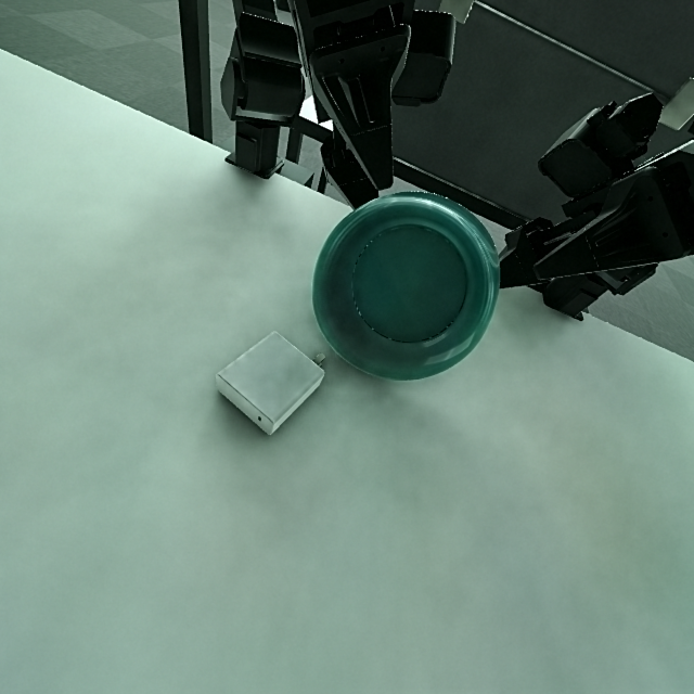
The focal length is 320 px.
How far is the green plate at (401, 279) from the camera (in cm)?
29.5
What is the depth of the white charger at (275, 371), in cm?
25.1
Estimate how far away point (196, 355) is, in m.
0.27
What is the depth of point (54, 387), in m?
0.23
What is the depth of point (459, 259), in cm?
28.7
